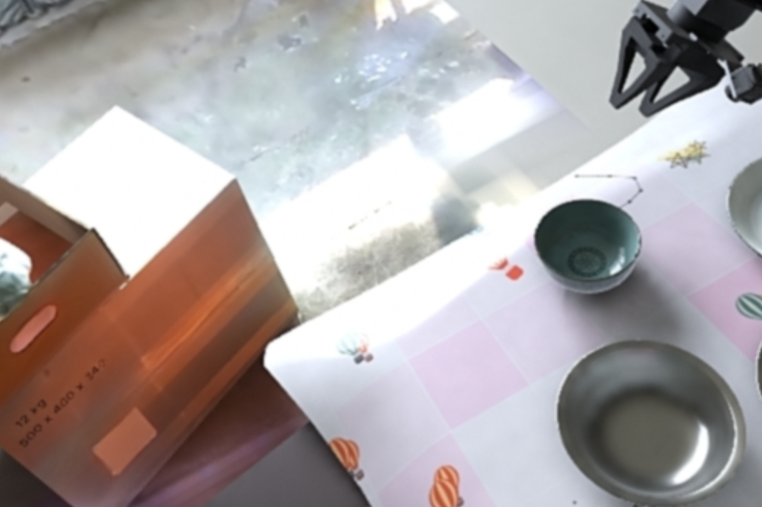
| the green ceramic bowl at [581, 254] span across | 4.3 inches |
| depth at the steel bowl at [690, 438] | 29.7 inches |
